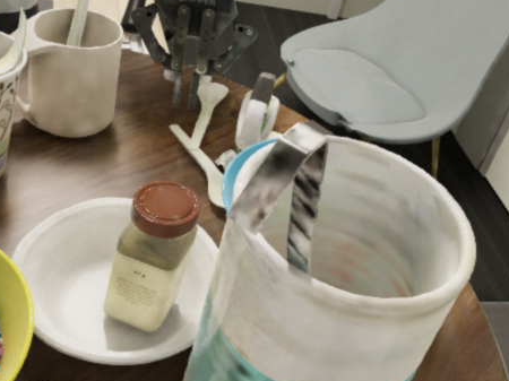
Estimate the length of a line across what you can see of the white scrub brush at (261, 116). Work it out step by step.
Real size ≈ 3.8 cm
Opposite edges: (239, 110), (274, 120)
Apparent size = √((274 - 239)² + (120 - 110)²) = 36 px
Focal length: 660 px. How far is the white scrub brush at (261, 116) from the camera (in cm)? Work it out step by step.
Depth = focal length × real size / apparent size = 660 × 3.8 / 36 = 69.7 cm
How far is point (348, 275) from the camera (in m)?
0.443
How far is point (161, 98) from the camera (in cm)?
72.9
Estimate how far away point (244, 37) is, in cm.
69.1
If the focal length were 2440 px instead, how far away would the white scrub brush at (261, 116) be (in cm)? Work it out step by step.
Depth = focal length × real size / apparent size = 2440 × 3.8 / 36 = 257.6 cm
